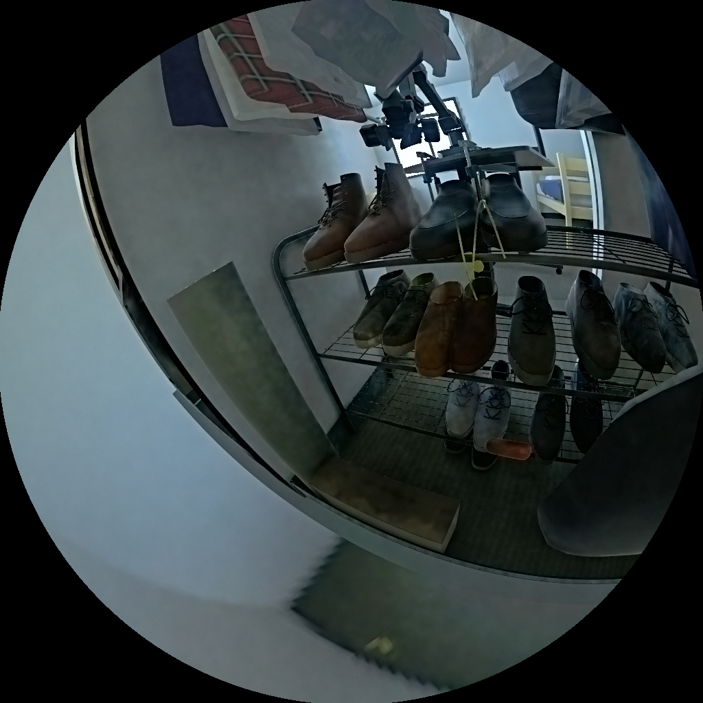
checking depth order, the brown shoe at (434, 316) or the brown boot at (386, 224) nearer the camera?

The brown boot.

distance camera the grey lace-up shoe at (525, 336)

Around 332 millimetres.

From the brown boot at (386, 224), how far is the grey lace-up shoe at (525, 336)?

Around 298 millimetres.

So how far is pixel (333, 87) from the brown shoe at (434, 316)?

Around 462 millimetres.

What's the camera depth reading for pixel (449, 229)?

Around 262 millimetres.

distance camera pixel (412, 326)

Around 486 millimetres.

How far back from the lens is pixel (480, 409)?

Around 512 millimetres.

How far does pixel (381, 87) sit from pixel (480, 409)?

Around 747 millimetres.

